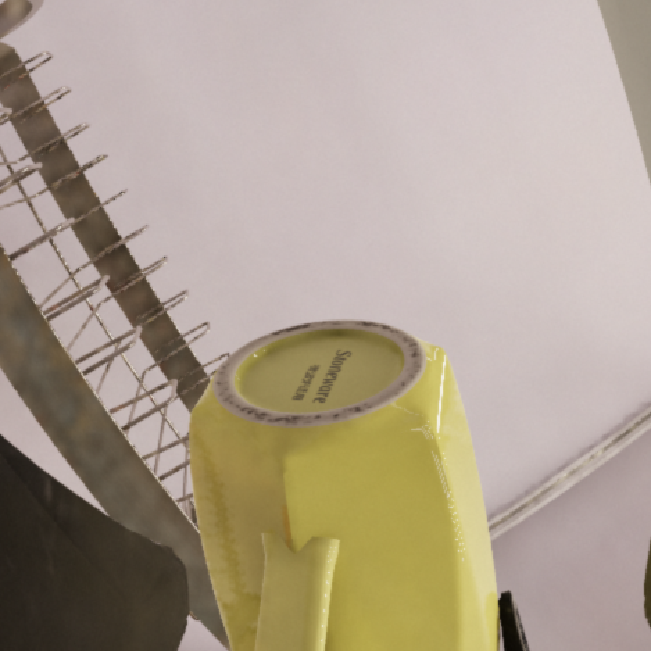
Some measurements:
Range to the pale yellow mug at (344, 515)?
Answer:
About 156 millimeters from the camera.
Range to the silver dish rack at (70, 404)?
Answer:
About 295 millimeters from the camera.
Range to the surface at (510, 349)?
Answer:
About 912 millimeters from the camera.
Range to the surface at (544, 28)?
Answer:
About 717 millimeters from the camera.
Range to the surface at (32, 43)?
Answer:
About 581 millimeters from the camera.
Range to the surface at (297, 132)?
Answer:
About 695 millimeters from the camera.
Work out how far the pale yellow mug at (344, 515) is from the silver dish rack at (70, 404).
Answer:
I'd say 179 millimeters.
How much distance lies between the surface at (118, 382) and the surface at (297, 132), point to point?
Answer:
Just about 333 millimeters.
